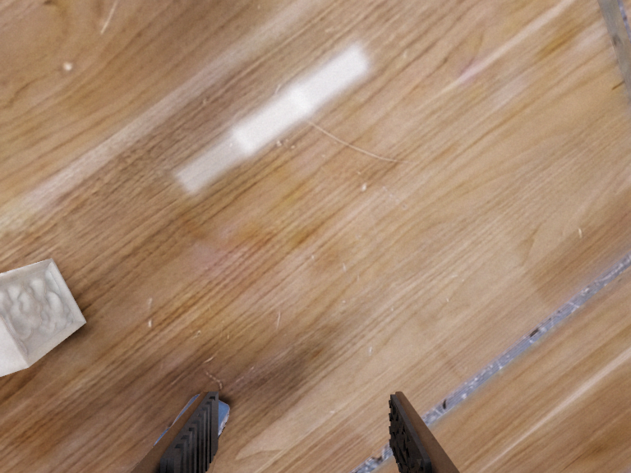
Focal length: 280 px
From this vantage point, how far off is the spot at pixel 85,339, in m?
0.210
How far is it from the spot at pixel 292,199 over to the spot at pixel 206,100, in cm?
8.9
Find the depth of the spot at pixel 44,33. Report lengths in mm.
172
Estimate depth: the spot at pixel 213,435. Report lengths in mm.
114
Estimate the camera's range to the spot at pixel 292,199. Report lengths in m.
0.216
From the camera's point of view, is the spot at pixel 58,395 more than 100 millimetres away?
Yep
